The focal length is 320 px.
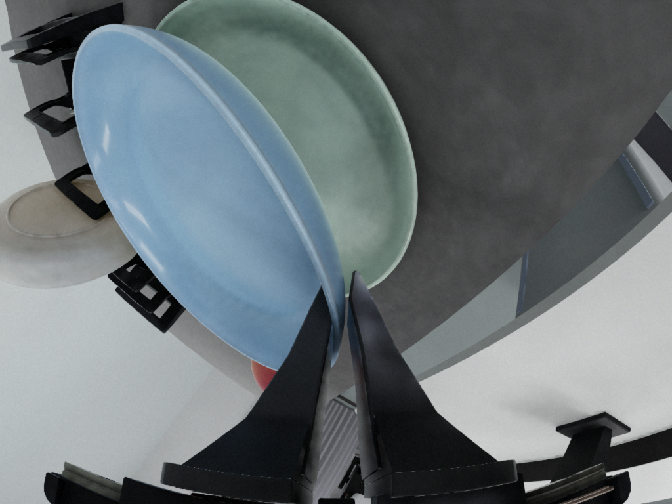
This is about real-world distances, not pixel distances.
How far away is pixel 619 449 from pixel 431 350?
4.783 ft

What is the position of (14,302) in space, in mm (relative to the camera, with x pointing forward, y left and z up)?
(529, 859, -134)

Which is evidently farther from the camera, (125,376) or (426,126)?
(125,376)

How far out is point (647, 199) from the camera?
0.246m

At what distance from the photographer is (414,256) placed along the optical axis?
0.614 ft

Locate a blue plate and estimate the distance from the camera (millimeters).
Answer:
(212, 249), 175 millimeters

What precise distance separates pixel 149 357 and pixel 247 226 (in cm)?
176.5

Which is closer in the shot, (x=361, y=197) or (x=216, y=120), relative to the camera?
(x=216, y=120)

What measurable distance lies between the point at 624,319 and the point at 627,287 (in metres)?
0.029

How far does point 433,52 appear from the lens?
10.6cm

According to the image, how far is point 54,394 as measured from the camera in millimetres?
792

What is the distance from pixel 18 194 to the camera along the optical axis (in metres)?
0.214

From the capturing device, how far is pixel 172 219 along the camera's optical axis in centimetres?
18.6

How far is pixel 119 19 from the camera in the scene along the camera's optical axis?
0.151 metres

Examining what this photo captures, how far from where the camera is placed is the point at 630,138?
0.083 m

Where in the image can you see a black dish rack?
(64, 27)

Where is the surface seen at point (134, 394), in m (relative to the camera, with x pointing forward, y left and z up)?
(1.472, 1.176, -0.830)

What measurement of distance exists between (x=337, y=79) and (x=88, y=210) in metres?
0.259
